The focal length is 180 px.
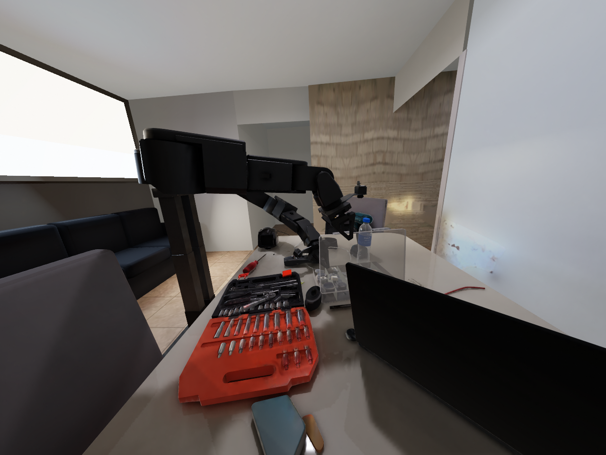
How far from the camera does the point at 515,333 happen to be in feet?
0.60

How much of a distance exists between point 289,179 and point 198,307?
85.6 centimetres

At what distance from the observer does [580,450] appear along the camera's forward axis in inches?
7.24

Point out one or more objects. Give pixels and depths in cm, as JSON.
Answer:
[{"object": "socket tool case", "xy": [271, 333], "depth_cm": 42.6}, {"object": "black oval cap", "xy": [310, 304], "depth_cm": 50.8}, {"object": "blue-grey case", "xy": [273, 427], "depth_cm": 26.3}]

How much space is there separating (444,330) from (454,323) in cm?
2.1

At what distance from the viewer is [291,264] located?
2.635 ft

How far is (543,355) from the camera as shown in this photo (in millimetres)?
174

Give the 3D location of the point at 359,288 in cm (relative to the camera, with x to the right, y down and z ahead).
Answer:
(10.3, 11.1, 32.6)

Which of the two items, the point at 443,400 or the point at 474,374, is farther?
the point at 443,400

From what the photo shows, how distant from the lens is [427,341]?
0.27 metres

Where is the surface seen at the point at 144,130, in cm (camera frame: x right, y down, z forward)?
(-26.3, -16.1, 29.6)

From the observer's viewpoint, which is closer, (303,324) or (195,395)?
(195,395)

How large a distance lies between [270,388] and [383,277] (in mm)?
276

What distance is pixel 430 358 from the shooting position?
274mm

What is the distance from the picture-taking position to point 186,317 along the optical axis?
0.91 metres

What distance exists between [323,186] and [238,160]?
197 millimetres

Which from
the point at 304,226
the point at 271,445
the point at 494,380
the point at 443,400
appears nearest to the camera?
the point at 494,380

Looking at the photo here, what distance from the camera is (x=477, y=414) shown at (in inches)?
10.05
